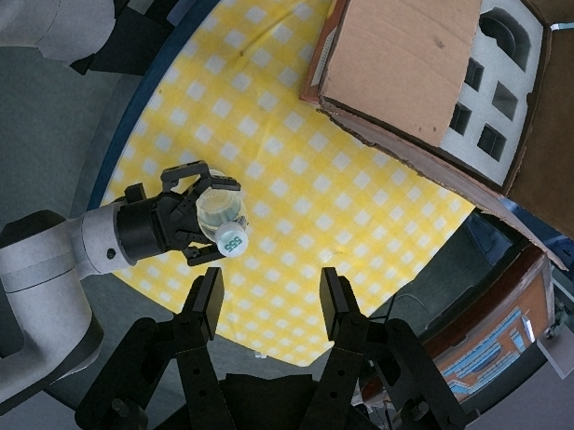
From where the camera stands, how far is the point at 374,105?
0.789ft

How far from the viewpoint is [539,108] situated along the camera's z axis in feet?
0.763

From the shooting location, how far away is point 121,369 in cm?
7.0

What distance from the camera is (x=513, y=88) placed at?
23.5 cm

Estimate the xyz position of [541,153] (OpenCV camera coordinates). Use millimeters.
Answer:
(364, -89, 232)

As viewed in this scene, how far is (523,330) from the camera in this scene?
821 millimetres

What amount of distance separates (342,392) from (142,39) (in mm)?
652

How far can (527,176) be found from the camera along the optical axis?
256 mm

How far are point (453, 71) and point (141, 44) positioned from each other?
59.3 cm

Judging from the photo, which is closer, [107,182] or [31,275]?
[31,275]

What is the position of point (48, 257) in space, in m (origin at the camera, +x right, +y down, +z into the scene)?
(-0.229, 0.041, 0.170)

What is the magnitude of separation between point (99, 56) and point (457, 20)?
0.566 metres

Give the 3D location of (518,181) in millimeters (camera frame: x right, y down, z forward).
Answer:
(347, -52, 274)

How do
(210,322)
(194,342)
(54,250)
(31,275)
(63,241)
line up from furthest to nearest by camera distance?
(63,241) > (54,250) > (31,275) > (210,322) > (194,342)

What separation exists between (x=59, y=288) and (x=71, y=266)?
0.034m

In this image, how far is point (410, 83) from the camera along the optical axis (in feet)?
0.756

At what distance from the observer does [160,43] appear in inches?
19.37

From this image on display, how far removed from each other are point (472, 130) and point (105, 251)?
48.1cm

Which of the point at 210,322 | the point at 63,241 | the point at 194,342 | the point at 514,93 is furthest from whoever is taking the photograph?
the point at 514,93

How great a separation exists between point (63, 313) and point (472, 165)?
1.673 feet

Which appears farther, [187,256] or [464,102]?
[187,256]

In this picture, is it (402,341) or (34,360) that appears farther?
(34,360)

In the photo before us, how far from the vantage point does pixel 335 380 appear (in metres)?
0.071
